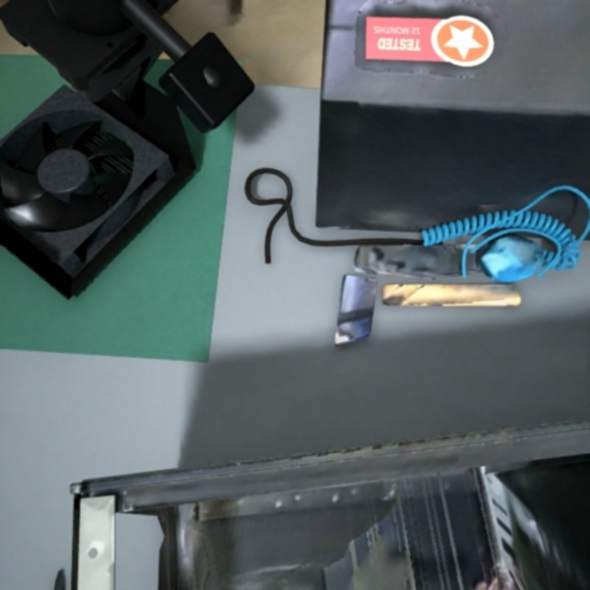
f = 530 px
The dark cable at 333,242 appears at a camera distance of 0.430 meters.
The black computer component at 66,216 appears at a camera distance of 0.411 meters.
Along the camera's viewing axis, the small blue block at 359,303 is 0.411 meters out.
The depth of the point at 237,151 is 0.474 meters.
